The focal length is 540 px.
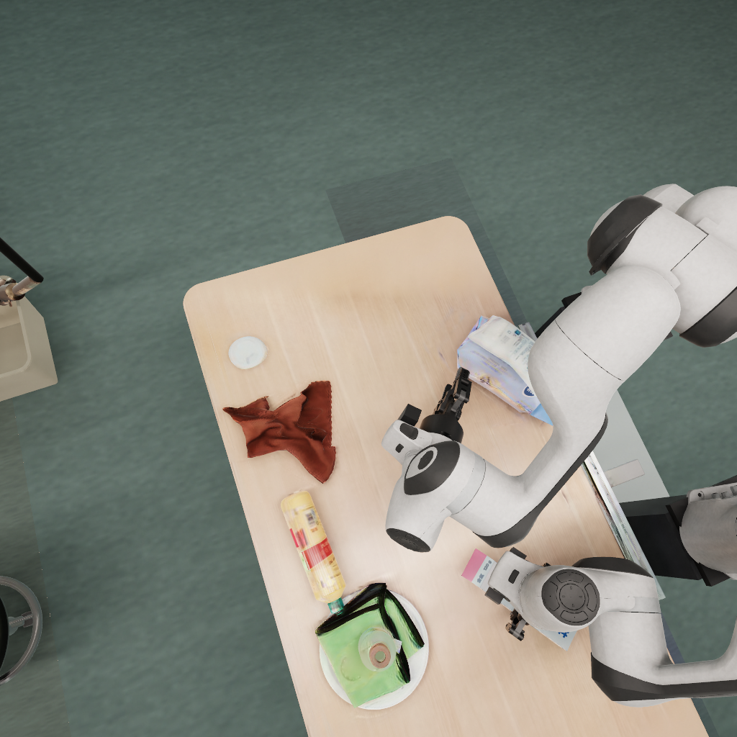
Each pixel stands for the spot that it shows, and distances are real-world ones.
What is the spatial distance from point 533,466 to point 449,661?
505 mm

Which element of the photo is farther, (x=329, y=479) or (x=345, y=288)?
(x=345, y=288)

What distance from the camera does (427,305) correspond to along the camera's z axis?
48.97 inches

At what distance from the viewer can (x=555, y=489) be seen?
0.72 metres

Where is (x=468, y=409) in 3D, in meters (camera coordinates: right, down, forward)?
(0.217, 0.089, 1.176)

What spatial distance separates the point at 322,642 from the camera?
0.99 metres

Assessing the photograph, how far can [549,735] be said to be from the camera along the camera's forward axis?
1.00 metres

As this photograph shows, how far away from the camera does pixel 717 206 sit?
2.190 feet

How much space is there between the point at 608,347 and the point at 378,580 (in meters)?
0.68

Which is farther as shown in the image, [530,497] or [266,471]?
[266,471]

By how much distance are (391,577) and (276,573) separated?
0.23 m

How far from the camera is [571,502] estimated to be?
3.713 ft

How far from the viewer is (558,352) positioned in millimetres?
632

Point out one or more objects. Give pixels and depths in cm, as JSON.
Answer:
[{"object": "white round disc", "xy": [252, 350], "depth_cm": 117.7}, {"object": "brown cloth", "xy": [286, 424], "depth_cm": 110.9}, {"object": "yellow bottle", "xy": [313, 549], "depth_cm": 100.8}, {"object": "green cloth", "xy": [354, 620], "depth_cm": 100.8}]

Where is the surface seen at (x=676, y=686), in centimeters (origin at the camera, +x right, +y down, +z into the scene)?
(37.1, 38.4, 65.1)

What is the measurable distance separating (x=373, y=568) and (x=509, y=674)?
1.045 ft

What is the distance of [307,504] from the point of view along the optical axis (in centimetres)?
103.8
